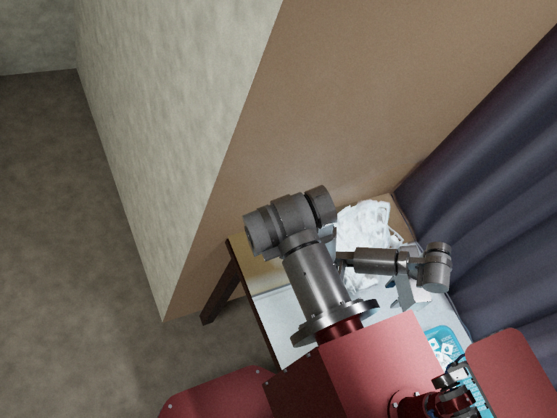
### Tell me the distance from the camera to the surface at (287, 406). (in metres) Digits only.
0.86

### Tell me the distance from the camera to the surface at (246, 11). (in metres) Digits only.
0.82

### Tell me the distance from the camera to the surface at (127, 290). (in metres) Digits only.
2.06

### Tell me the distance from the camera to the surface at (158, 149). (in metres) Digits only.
1.49

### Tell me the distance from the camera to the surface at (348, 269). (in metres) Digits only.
1.46

